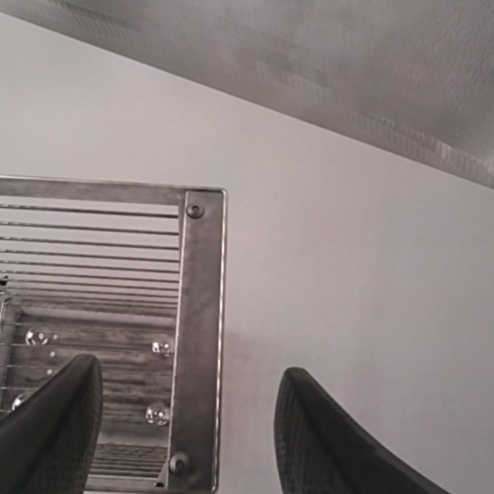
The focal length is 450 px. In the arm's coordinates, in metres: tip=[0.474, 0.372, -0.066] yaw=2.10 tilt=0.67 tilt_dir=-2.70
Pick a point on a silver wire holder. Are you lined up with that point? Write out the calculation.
Silver wire holder: pixel (136, 356)
Where the gripper would land, going straight down: (184, 395)
Offset right in the picture: about -0.023 m
Offset up in the picture: about 0.036 m
Picture right, in the arm's axes = (cos(yaw), sin(yaw)) = (cos(2.10), sin(2.10)) = (-0.505, 0.863)
Picture up, in the arm's axes = (-sin(yaw), cos(yaw)) = (-0.863, -0.505)
Move = offset right * picture right + offset up * picture up = -0.023 * (-0.505, 0.863) + 0.036 * (-0.863, -0.505) = (-0.019, -0.038) m
New position = tip + move = (0.474, 0.372) + (-0.019, -0.038) = (0.455, 0.334) m
Distance to move = sqrt((-0.019)^2 + (-0.038)^2) = 0.042 m
Lined up (within 0.02 m)? 0.042 >= 0.02, so no
